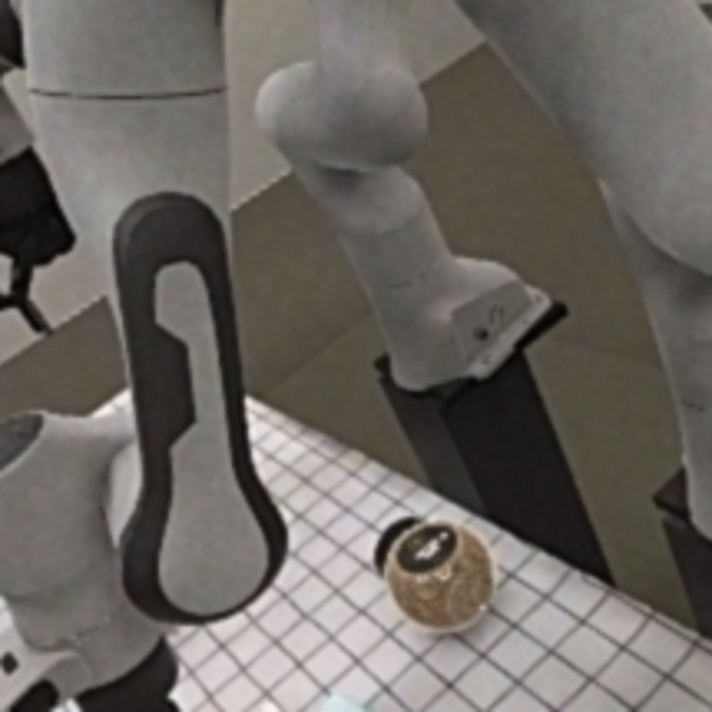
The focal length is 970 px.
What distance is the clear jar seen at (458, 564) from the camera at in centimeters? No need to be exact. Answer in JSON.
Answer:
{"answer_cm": 82}
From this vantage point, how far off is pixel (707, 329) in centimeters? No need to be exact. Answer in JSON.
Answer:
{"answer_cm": 68}
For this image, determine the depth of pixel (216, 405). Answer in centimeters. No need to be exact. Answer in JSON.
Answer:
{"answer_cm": 55}
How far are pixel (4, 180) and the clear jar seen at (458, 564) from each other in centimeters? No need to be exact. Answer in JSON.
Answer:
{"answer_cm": 52}
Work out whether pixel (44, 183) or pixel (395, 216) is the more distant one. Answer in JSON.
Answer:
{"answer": "pixel (395, 216)"}
